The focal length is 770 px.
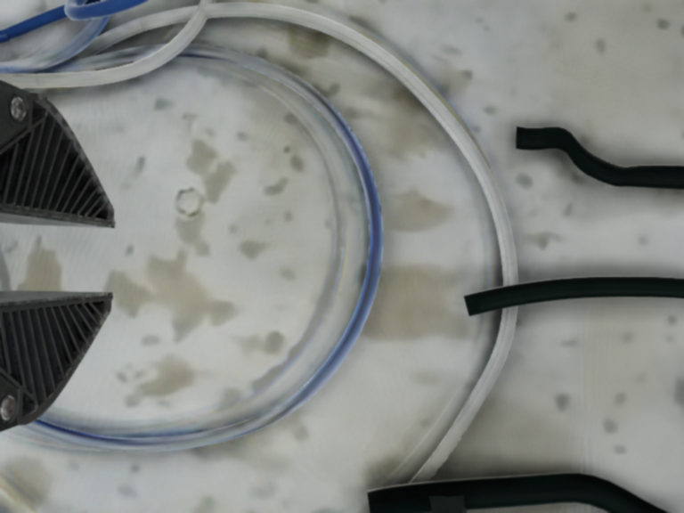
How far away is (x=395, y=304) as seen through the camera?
28.5 centimetres

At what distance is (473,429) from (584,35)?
14.8cm

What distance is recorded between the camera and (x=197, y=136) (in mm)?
295

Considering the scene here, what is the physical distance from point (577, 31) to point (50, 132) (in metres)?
0.20

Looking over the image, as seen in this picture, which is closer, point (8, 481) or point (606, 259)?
point (606, 259)

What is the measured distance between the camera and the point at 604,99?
0.28 meters

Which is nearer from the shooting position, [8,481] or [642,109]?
[642,109]

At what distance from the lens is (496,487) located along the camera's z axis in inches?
10.66

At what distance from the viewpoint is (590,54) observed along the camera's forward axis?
0.28 metres

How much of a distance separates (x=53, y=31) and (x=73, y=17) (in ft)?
0.20

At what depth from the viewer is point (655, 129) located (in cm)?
27.4

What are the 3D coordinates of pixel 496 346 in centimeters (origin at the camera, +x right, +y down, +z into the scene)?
(5.5, 3.2, 27.5)

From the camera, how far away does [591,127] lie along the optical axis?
10.90 inches

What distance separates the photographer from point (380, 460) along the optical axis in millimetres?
285

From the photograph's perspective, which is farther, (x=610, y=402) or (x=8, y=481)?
(x=8, y=481)

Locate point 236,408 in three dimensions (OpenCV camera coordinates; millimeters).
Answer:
(-40, 57, 292)

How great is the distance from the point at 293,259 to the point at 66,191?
0.425ft
